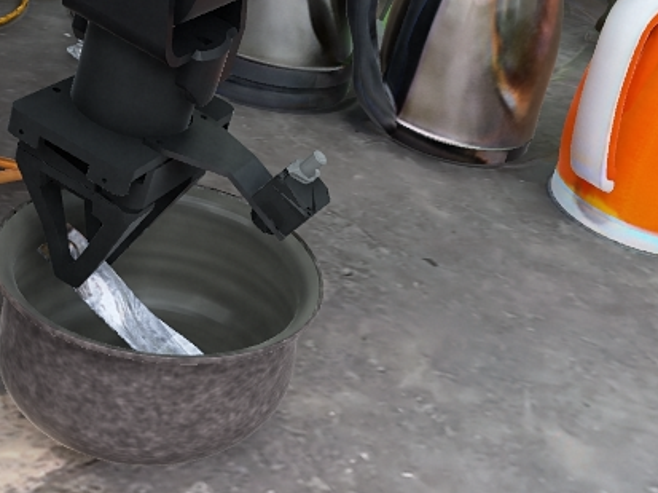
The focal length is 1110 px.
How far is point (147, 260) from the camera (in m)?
0.65
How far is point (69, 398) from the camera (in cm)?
52.2
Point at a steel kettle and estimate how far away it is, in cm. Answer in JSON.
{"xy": [486, 75], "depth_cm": 91.7}
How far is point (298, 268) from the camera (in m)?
0.60
